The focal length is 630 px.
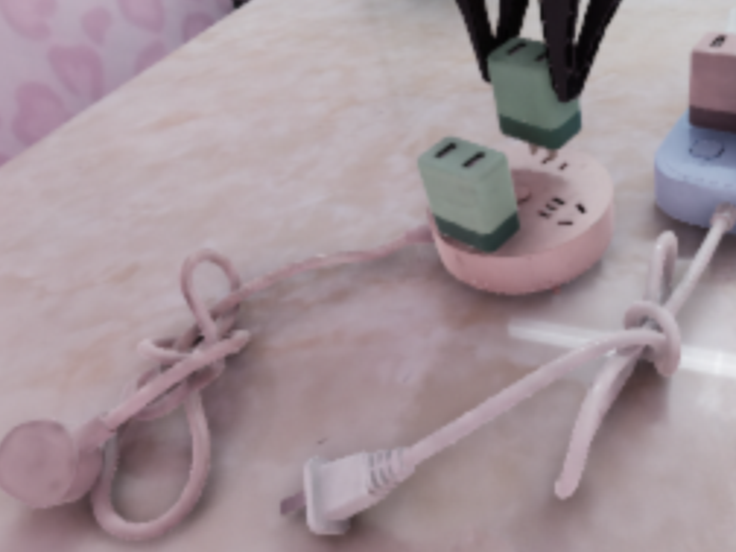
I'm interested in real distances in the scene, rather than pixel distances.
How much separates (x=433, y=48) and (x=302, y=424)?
397 mm

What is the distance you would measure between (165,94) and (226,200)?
23.1cm

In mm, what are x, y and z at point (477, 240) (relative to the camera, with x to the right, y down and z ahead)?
(58, -17, 302)

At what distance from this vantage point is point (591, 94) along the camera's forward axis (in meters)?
0.44

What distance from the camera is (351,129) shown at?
0.50 metres

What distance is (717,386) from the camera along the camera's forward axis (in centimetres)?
24.0

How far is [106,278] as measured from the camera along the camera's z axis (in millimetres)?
446

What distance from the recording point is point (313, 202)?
441mm

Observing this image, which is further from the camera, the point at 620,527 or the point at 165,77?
the point at 165,77

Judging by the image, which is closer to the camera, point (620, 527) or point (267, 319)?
point (620, 527)

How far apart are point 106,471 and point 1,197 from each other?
0.35m

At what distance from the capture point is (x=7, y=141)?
699mm

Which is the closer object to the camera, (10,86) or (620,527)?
(620,527)

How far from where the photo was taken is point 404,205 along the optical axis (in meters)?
0.41

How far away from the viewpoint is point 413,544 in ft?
0.79

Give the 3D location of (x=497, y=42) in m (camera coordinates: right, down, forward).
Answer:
(0.071, -0.120, 0.319)

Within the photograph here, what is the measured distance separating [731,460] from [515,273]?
0.428 ft
